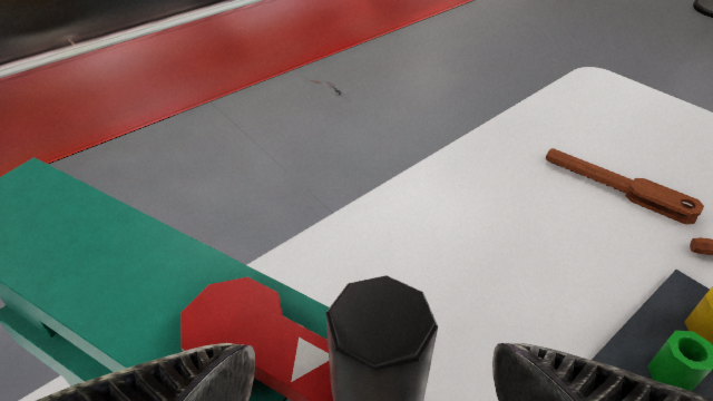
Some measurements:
Looking through the gripper camera, what's the vertical distance between the gripper's aim line and the surface at (38,258)? Jog 0.002 meters up.
Tell me whether the surface at (78,297) is left or right of the end effector. Left.
Tell me how to nudge the arm so it's aiming right at the surface at (682,375). About 0.237 meters right and 0.156 meters down.
